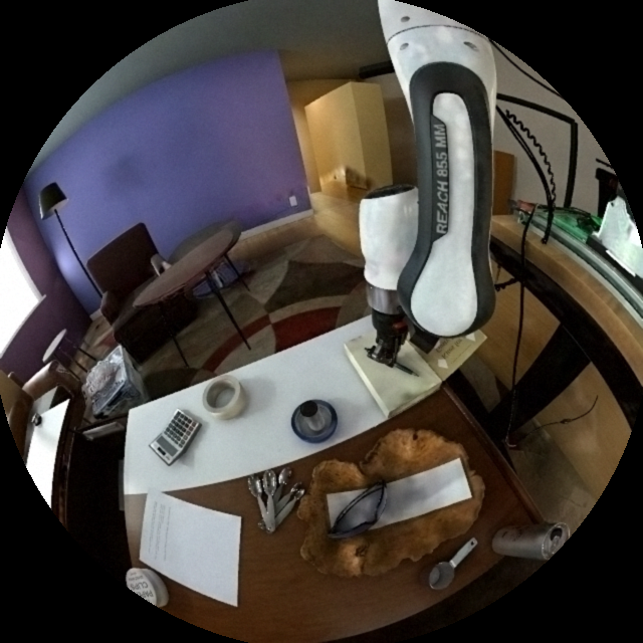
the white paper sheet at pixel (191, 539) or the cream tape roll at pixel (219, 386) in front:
white paper sheet
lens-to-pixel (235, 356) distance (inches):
46.7
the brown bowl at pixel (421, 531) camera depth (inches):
9.0
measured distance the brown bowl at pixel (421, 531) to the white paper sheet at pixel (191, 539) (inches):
17.5
